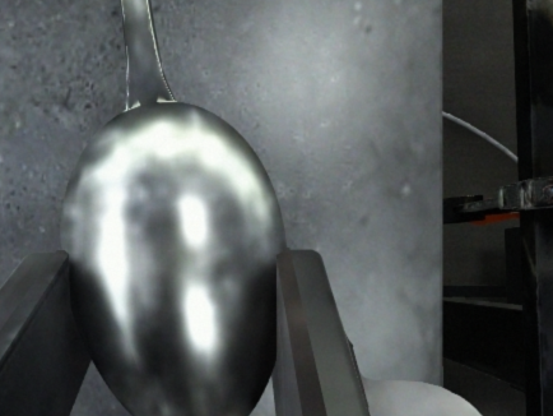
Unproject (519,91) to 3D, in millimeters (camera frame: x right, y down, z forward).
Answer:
(161, -77, 338)

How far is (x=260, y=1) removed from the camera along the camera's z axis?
0.823 feet

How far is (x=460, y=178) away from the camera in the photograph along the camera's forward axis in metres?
1.27

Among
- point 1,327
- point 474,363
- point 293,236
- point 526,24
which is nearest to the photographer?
point 1,327

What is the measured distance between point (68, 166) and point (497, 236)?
123.3 cm

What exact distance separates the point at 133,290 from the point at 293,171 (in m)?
0.18

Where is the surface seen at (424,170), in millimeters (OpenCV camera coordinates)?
(74, -18, 248)

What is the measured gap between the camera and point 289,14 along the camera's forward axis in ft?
0.82

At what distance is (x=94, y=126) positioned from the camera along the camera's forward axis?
0.23m

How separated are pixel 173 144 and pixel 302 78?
187 mm

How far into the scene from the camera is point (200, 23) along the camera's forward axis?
0.807ft

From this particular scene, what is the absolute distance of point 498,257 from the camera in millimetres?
1255

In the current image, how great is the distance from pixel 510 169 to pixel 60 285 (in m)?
1.38

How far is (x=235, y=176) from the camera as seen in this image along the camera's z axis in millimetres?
72

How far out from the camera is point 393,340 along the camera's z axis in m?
0.23

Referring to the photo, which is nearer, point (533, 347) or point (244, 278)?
point (244, 278)

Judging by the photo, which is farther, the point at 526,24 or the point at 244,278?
the point at 526,24

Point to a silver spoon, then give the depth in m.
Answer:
[172, 211], 0.066 m
